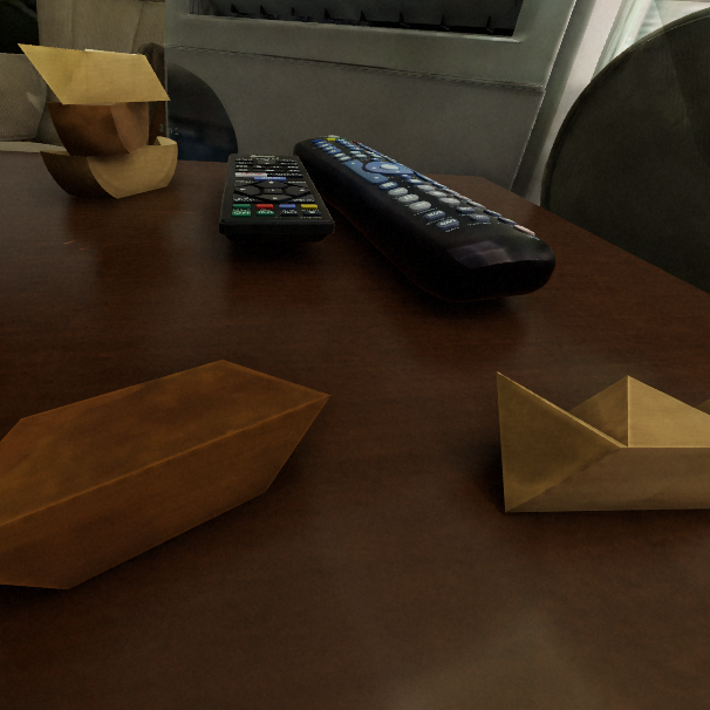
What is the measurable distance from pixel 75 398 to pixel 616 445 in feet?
0.38

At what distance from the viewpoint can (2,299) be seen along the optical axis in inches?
4.68

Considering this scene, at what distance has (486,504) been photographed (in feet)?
0.29

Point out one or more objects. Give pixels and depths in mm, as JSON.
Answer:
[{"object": "larger black remote", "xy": [451, 251], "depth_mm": 135}]

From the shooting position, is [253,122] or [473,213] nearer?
[473,213]

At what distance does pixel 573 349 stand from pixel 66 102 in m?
0.23

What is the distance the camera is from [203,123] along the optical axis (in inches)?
18.20

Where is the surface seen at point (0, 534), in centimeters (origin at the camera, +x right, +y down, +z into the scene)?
(-4.6, 2.3, 4.9)

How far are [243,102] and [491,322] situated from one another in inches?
17.13

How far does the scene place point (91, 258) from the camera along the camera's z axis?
147 millimetres

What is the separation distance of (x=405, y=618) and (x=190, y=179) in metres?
0.26

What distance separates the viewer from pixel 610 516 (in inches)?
3.58

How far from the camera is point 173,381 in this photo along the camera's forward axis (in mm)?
74

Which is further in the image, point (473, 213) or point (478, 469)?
point (473, 213)

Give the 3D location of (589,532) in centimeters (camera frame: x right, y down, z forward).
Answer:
(4.6, 3.5, 8.7)

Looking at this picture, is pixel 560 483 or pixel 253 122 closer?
pixel 560 483

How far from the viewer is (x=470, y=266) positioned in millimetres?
133

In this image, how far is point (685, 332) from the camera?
0.16 m
